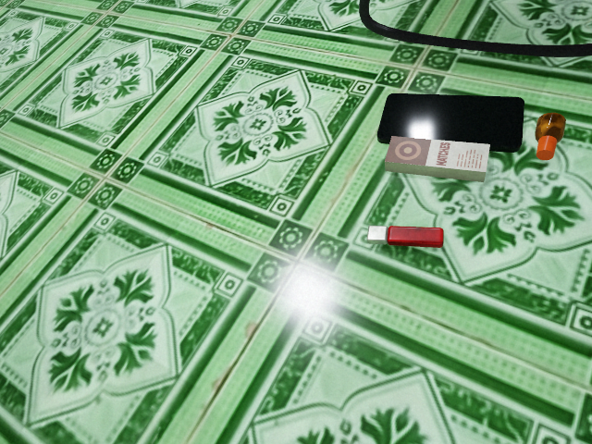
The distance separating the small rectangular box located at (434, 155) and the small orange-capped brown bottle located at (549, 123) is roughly 6 in.
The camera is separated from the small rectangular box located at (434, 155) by 26 in.
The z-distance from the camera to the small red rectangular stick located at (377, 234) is 24 in.
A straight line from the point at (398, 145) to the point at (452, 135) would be 3 in long.
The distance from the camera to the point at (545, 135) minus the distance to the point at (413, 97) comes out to -5 in.
